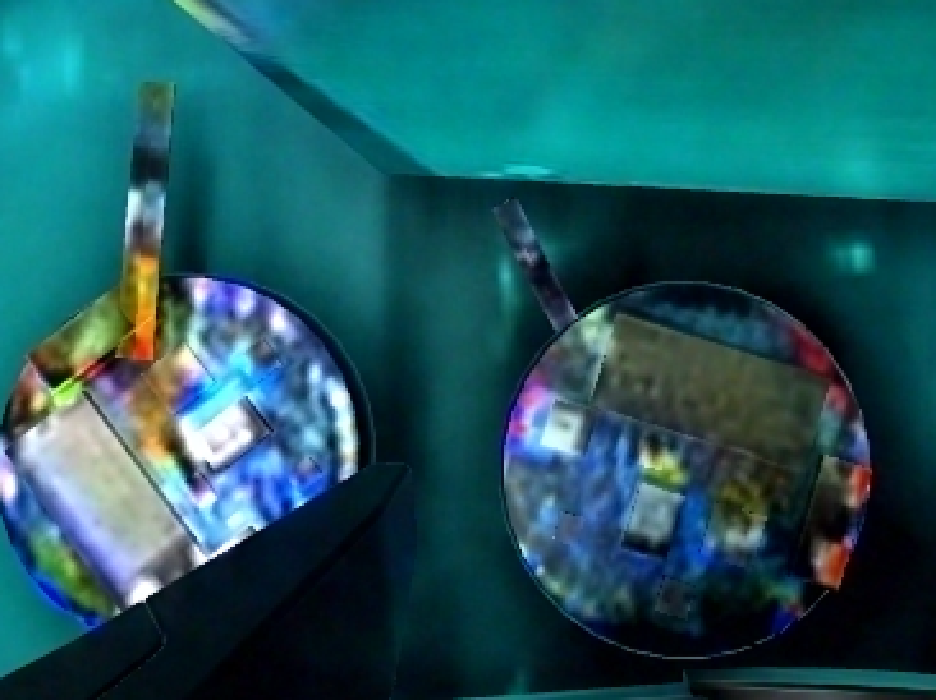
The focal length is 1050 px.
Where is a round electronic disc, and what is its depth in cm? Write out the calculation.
Location: (719, 425)
Opposite edges: (679, 281), (690, 659)
Apparent span = √((690 - 679)² + (659 - 281)²) = 378 px
True span ≈ 4.5 cm
Distance from the camera = focal length · true span / apparent span = 1050 · 4.5 / 378 = 12.5 cm
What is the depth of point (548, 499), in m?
0.126
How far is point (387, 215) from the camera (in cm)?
14.1
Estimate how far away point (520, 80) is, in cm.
9.1
